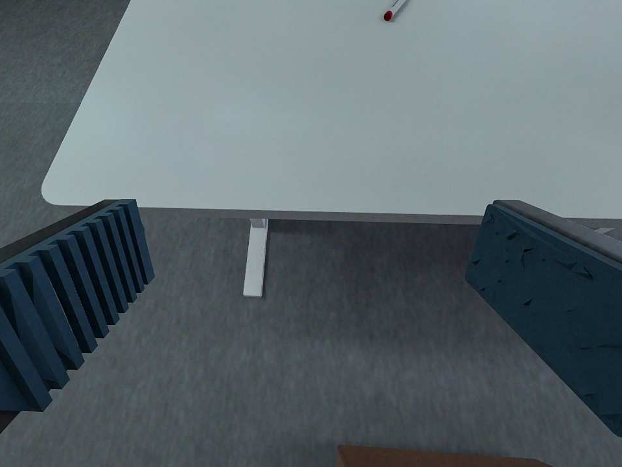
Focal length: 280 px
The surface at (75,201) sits 13.2 in from the camera.
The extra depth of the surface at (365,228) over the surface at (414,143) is 31.0 in.
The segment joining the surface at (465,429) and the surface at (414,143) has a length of 37.7 in.
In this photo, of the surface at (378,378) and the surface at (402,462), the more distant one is the surface at (378,378).
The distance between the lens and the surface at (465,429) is 36.2 in.
